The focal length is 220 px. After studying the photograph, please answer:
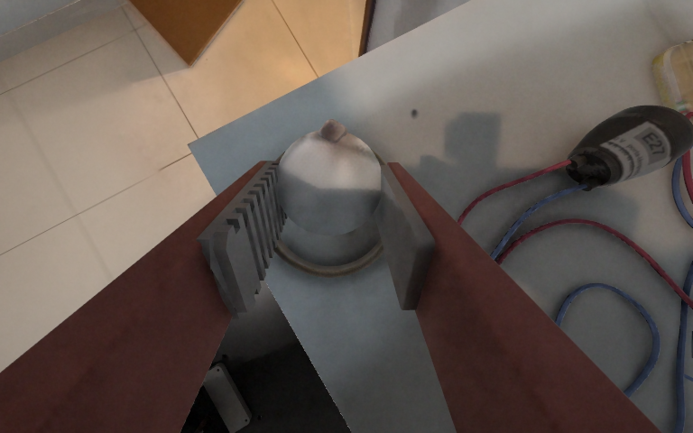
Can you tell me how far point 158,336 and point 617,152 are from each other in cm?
20.3

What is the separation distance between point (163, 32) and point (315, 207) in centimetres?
113.4

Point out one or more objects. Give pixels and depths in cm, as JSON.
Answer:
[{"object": "tape roll", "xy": [302, 266], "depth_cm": 12.5}, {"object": "red wire", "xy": [531, 176], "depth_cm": 14.0}, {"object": "black lamp socket", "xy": [625, 159], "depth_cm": 12.0}, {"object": "long blue wire", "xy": [677, 193], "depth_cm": 15.2}]

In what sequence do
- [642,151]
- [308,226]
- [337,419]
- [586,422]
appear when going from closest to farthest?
[586,422], [308,226], [642,151], [337,419]

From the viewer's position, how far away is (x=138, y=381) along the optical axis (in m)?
0.023

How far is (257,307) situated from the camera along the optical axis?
0.592 m

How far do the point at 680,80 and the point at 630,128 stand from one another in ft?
0.301

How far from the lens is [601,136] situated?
0.128m

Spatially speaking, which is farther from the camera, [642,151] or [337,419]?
[337,419]

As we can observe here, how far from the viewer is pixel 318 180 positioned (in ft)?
0.212

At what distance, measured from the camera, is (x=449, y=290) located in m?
0.031

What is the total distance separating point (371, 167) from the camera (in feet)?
0.214

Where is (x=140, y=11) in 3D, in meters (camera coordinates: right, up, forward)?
(-0.639, 0.636, 0.675)

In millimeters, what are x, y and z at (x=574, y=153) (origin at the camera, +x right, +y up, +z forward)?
(143, 39, 137)

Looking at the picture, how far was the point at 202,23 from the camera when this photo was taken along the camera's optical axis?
85.1cm

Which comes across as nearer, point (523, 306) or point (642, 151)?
point (523, 306)

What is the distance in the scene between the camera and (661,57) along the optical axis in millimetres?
154

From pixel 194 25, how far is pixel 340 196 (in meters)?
1.201
